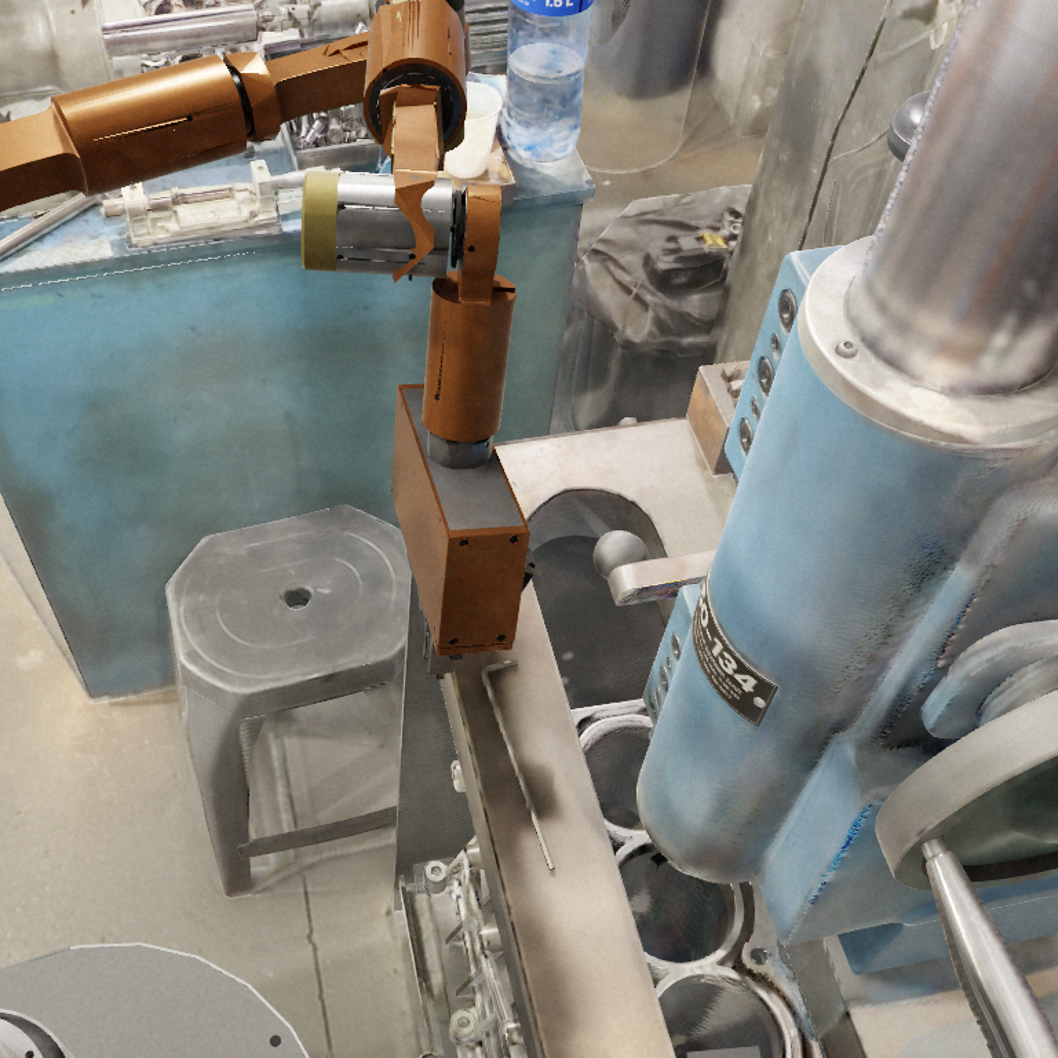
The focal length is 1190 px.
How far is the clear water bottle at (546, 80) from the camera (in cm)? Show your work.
Actual size: about 8.3 cm
Opposite edges: (507, 79), (584, 81)
Size in pixels = sqrt((584 - 507)^2 + (81 - 79)^2) = 77 px
Depth = focal length * actual size / size in pixels = 1190 * 8.3 / 77 = 128.3 cm
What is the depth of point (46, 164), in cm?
76.5
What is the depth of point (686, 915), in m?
0.889
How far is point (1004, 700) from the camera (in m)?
0.440
